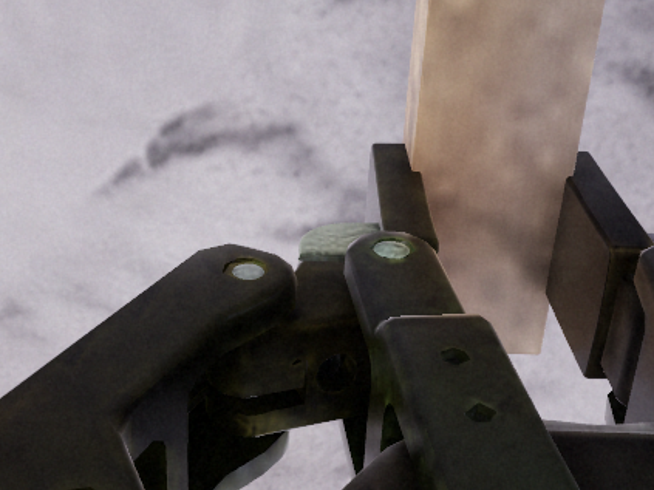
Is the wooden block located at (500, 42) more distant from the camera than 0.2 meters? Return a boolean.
False
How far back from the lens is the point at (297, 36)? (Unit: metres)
0.246 meters
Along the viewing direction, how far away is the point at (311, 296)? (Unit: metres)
0.126 meters
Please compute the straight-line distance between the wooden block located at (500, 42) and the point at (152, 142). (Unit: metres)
0.133 meters
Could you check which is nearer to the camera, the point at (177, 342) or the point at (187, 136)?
The point at (177, 342)
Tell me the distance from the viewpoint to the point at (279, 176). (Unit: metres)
0.265 meters
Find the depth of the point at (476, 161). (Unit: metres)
0.155 meters
